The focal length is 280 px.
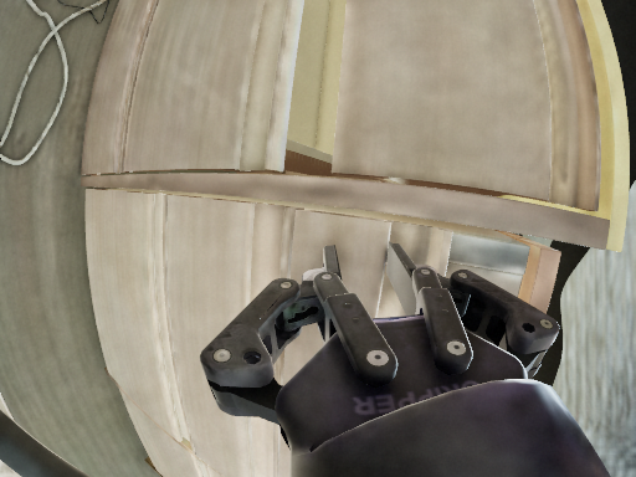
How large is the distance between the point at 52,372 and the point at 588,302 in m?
0.974

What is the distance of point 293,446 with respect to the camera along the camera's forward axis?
0.180 ft

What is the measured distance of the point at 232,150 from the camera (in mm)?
216

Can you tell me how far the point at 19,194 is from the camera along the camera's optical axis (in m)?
0.287

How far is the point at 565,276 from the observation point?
346mm

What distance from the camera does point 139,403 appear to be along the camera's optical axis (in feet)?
1.241

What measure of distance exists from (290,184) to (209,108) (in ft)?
0.385

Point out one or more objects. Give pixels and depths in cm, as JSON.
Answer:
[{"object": "drawer", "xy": [131, 35], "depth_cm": 29.8}]

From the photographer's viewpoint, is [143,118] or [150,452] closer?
[143,118]

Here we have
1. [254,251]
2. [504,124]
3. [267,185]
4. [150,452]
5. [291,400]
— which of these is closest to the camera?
[291,400]

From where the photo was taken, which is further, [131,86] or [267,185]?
[131,86]

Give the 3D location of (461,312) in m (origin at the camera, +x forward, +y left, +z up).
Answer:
(0.122, -0.071, -0.036)

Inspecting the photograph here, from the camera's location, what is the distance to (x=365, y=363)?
0.227ft

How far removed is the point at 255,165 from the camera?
22.4 cm

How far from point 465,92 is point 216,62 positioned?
0.710ft

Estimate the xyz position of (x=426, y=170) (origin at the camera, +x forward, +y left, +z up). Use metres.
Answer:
(0.161, -0.068, 0.042)

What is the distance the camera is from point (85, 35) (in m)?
0.310

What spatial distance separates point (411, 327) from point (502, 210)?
97 mm
